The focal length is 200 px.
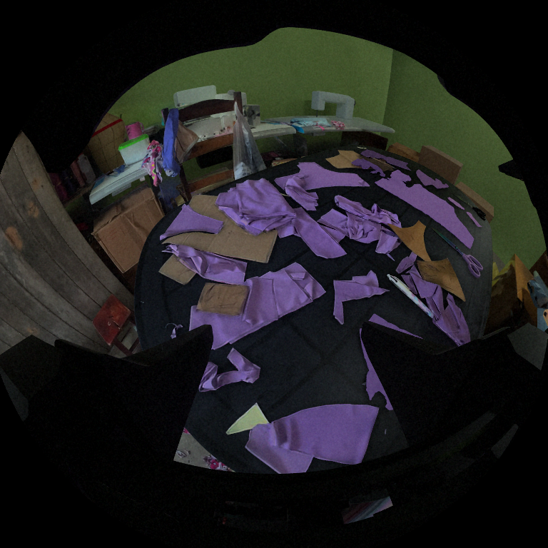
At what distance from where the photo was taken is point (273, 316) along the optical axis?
302 millimetres

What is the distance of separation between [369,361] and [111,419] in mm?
307

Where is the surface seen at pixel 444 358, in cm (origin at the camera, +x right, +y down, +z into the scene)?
(5.7, 2.8, 4.6)

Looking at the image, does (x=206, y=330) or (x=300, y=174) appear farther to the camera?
(x=300, y=174)

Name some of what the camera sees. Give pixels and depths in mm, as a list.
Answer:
- wide purple fabric scrap (268, 289): 335 mm
- flat purple cut panel (310, 170): 620 mm
- crumpled purple offcut (365, 235): 419 mm

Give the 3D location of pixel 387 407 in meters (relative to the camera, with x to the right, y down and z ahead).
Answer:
(0.161, 0.190, 0.208)

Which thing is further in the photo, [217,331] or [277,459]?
[217,331]

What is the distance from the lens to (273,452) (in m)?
0.180

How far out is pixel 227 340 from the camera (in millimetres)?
278

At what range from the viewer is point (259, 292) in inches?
12.89

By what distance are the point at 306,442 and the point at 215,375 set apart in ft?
0.499

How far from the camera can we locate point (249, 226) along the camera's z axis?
0.423 meters

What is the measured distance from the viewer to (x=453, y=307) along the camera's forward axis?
0.965 feet

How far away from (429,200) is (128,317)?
1373mm

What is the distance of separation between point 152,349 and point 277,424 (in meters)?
0.220

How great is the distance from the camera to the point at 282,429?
0.201 metres

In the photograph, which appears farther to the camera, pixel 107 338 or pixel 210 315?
pixel 107 338

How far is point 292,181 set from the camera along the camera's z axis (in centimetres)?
52.5
